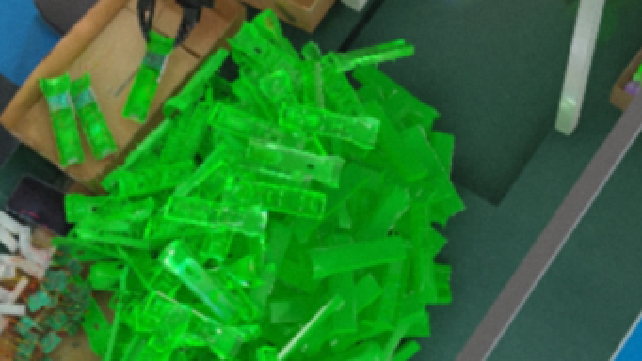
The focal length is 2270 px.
**Estimate the camera's range to the green housing at x=142, y=79. Reply in plain English.**
The range from the camera to the green housing at x=142, y=79 is 13.0 ft.

**What's the camera depth reading for the point at x=132, y=166? Reply in plain English.**
The photo places the point at x=132, y=166 at a depth of 12.7 ft.

**Need depth of the point at x=224, y=68 from the camera. Reply in plain English.**
The point at x=224, y=68 appears at a camera distance of 13.2 ft.

**Distance of the point at x=631, y=187 from the lens? Reply in plain English.**
The estimated depth of the point at x=631, y=187 from the camera is 12.8 ft.

**please estimate depth for the point at x=561, y=181
Reply in plain English.**
The depth of the point at x=561, y=181 is 12.9 ft.

**please estimate depth for the point at x=85, y=294
Reply in plain English.**
From where the picture was taken, the point at x=85, y=294 is about 12.5 ft away.

